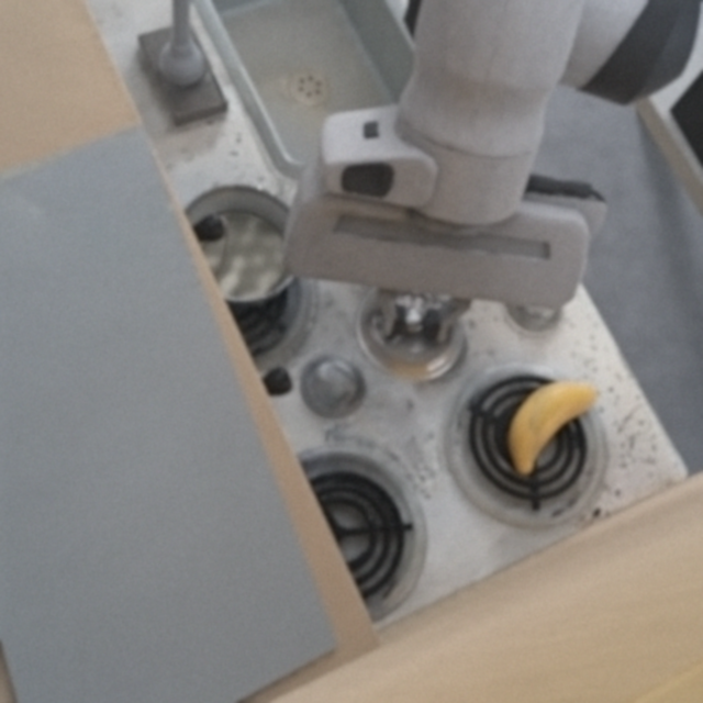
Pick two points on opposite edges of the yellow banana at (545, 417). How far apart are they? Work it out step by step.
Physical span ≈ 7.4 cm
Edge pixels: (511, 453), (579, 383)
Span in the image = sqrt((579 - 511)^2 + (453 - 383)^2) = 98 px
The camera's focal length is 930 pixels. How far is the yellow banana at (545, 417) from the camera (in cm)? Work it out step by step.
Depth = focal length * physical span / span in the image = 930 * 7.4 / 98 = 70.2 cm
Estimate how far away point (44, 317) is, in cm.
46.1
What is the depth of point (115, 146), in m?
0.500
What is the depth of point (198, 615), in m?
0.426
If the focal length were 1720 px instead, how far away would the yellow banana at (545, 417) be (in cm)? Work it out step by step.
Depth = focal length * physical span / span in the image = 1720 * 7.4 / 98 = 129.9 cm
